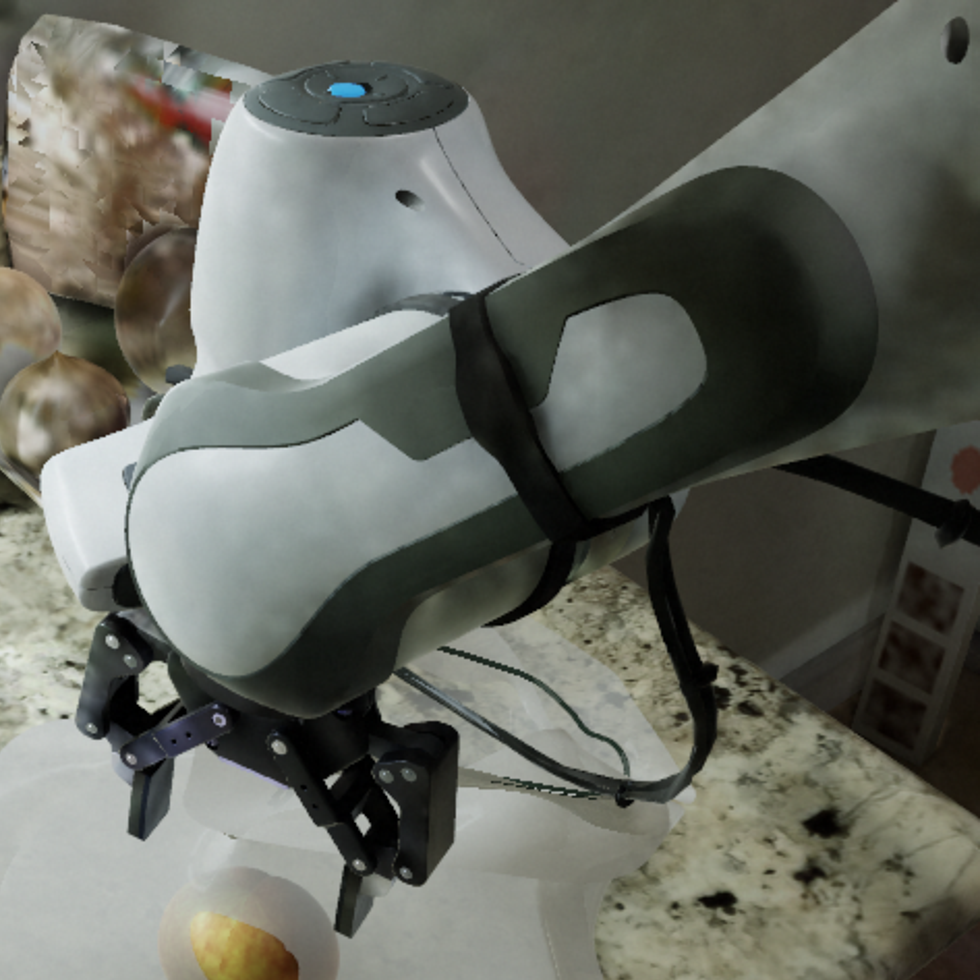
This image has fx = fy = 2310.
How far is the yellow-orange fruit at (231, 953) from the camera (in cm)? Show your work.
True size ≈ 3.8 cm
Endpoints: (195, 953), (291, 953)
Apparent size = 291 − 195 = 96 px
Distance = focal length × true size ÷ apparent size = 2310 × 3.8 ÷ 96 = 91.4 cm
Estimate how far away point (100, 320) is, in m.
1.36
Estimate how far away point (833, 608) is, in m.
2.47
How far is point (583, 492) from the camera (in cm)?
53.8
